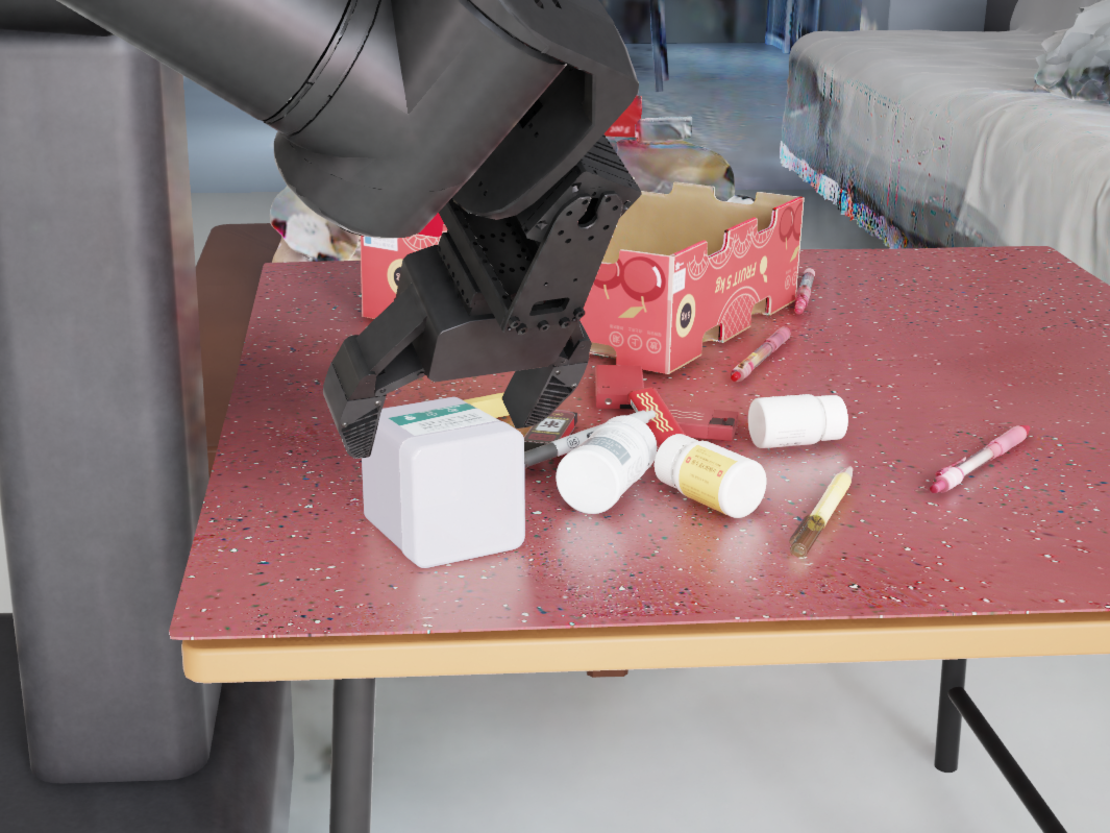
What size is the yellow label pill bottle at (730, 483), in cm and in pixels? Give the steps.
Physical size ≈ 5.7 cm
Opposite edges: (676, 458), (762, 498)
Size in pixels = √((762 − 676)² + (498 − 458)²) = 95 px
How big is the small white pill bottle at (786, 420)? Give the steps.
Physical size ≈ 5.1 cm
Opposite edges: (748, 424), (825, 417)
Size in pixels = √((825 − 748)² + (424 − 417)²) = 77 px
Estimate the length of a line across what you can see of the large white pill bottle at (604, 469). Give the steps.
Physical size ≈ 3.9 cm
Opposite edges: (580, 445), (625, 490)
Size in pixels = √((625 − 580)² + (490 − 445)²) = 64 px
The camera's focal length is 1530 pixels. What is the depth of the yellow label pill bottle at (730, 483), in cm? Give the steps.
Distance from the camera = focal length × physical size / size in pixels = 1530 × 5.7 / 95 = 91.8 cm
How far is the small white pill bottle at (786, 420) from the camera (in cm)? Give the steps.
Distance from the camera = focal length × physical size / size in pixels = 1530 × 5.1 / 77 = 101.3 cm
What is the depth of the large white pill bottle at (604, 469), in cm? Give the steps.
Distance from the camera = focal length × physical size / size in pixels = 1530 × 3.9 / 64 = 93.2 cm
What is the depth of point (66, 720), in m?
1.168
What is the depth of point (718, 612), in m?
0.794
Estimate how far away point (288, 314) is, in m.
1.337
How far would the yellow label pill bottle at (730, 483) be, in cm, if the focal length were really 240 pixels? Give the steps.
Distance from the camera = focal length × physical size / size in pixels = 240 × 5.7 / 95 = 14.4 cm
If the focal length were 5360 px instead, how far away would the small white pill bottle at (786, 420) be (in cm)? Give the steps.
Distance from the camera = focal length × physical size / size in pixels = 5360 × 5.1 / 77 = 355.0 cm
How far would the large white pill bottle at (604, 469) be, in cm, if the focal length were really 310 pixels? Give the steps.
Distance from the camera = focal length × physical size / size in pixels = 310 × 3.9 / 64 = 18.9 cm
